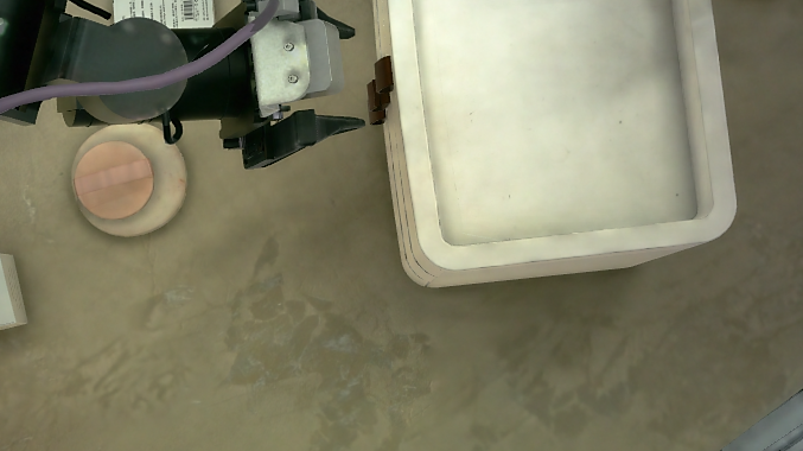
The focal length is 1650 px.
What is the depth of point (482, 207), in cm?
104.7
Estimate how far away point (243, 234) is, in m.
1.285
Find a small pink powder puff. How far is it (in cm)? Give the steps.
Location: (107, 185)
Edge pixels: (73, 179), (154, 179)
Span in the image = 154 − 73 = 81 px
Actual span ≈ 6.1 cm
Depth = focal length × actual span ÷ span in the image = 1650 × 6.1 ÷ 81 = 124.3 cm
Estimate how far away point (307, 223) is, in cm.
128.6
